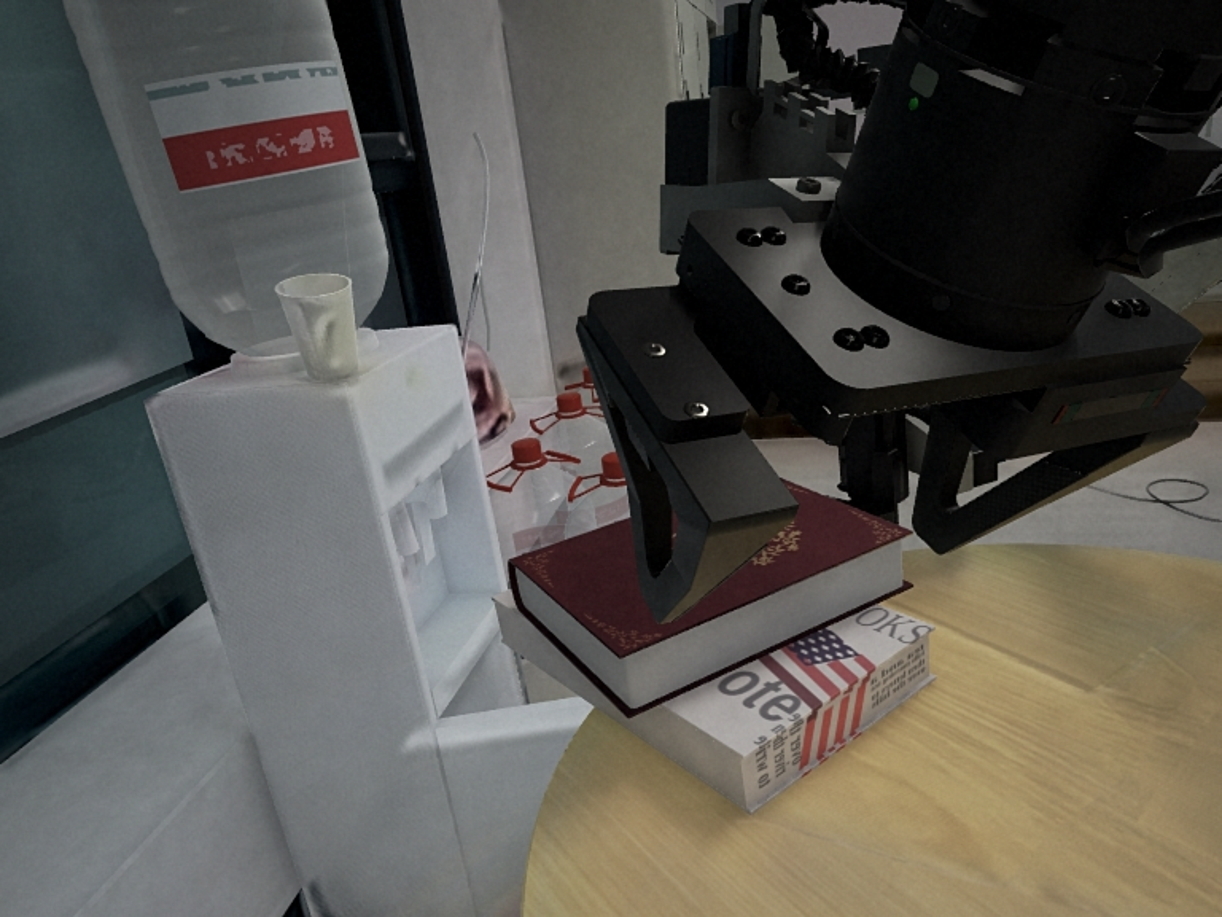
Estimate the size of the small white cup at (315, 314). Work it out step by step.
Actual span ≈ 12.0 cm
Edges: (312, 274), (322, 380)
Span in the image = sqrt((322 - 312)^2 + (380 - 274)^2) = 106 px
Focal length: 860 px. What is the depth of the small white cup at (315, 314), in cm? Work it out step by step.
Depth = focal length * actual span / span in the image = 860 * 12.0 / 106 = 97.4 cm
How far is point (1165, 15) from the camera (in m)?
0.128
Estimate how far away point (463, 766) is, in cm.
112.9
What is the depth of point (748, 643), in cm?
52.0
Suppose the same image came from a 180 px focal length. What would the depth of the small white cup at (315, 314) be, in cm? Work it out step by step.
Depth = focal length * actual span / span in the image = 180 * 12.0 / 106 = 20.4 cm
